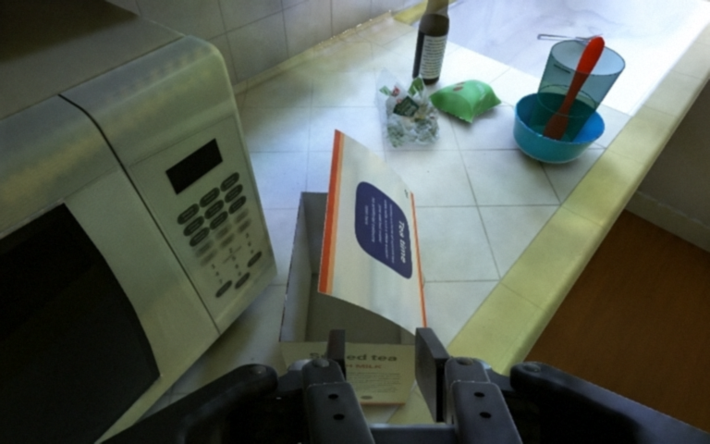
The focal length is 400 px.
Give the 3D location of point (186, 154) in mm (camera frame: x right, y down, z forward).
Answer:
(-99, -40, 232)

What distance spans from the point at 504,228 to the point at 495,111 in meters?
0.243

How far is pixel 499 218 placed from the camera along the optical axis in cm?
48.9

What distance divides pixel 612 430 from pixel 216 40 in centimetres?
64.1

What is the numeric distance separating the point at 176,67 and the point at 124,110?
0.037 metres

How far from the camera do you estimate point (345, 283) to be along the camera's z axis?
212mm

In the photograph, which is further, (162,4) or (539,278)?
(162,4)

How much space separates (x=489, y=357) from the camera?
37.5 cm

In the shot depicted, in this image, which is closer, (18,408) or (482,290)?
(18,408)

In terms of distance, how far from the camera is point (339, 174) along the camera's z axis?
258mm

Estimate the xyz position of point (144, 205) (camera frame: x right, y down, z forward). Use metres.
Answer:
(-0.118, -0.009, 0.223)

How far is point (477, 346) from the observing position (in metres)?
0.383

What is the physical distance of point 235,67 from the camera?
0.632m

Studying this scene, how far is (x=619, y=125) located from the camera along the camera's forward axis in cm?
61.6

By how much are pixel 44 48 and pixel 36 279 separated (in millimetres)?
126

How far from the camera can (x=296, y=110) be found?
625mm

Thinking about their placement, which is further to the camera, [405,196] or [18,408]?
[405,196]
